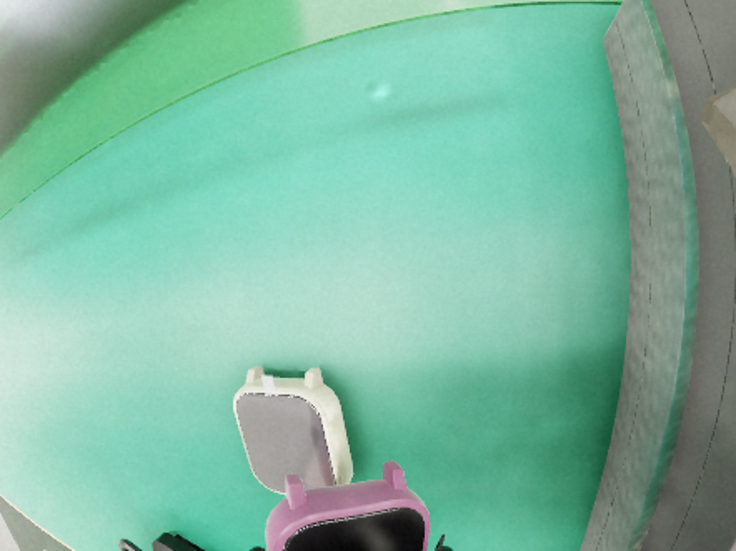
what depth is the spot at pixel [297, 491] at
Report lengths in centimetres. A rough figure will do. Approx. 7 centimetres
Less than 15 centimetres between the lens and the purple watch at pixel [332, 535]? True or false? True
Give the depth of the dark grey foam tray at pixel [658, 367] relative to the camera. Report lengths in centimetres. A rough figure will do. Approx. 8 centimetres
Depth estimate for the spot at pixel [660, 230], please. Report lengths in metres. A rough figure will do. Approx. 0.09 metres
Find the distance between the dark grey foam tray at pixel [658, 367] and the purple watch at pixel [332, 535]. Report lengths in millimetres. Approx. 97 millimetres
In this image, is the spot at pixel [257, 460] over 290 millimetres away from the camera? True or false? False
